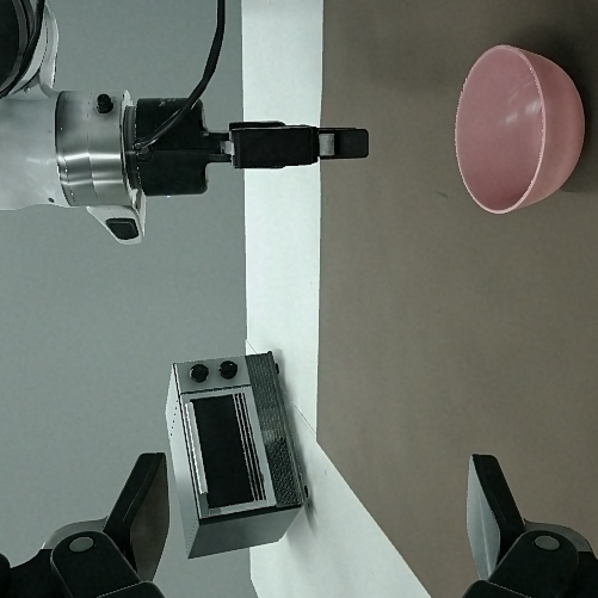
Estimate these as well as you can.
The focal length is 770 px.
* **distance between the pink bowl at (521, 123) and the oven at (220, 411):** 0.866m.
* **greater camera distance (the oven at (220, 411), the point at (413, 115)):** The oven at (220, 411).
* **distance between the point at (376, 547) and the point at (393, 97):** 0.578m.
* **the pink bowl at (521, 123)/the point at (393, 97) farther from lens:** The point at (393, 97).
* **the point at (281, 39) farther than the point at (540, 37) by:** 0.645m.
